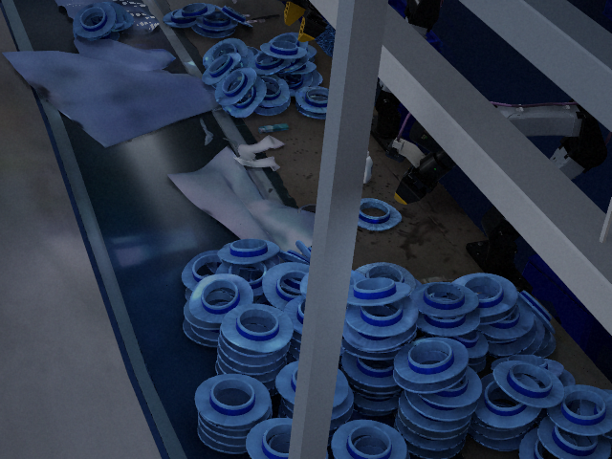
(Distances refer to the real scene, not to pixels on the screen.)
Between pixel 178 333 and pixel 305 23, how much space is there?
2.836 ft

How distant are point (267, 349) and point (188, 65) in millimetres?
1439

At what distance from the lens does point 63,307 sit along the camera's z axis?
2306 mm

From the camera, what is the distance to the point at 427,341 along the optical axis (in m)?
2.052

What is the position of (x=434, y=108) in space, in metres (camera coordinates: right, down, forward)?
(0.138, -0.130, 1.199)

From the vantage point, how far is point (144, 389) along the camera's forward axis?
212.5cm

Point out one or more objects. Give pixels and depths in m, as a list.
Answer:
- heaped blue ring (242, 296): 2.245 m
- light blue flanged ring (390, 220): 2.676 m
- white sheet (127, 98): 3.057 m

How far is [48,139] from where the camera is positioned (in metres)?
2.859

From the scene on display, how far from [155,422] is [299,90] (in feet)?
4.344

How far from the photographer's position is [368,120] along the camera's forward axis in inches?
42.86

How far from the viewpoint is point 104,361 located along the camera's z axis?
2179mm

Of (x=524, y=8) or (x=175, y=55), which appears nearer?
(x=524, y=8)

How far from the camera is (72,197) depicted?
104.61 inches

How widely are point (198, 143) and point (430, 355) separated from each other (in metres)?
1.088

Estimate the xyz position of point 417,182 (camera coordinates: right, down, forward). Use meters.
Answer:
(0.235, -0.100, 2.359)

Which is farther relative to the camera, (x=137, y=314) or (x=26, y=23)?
(x=26, y=23)

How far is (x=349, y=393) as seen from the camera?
206.1cm

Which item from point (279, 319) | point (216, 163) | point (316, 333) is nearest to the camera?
point (316, 333)
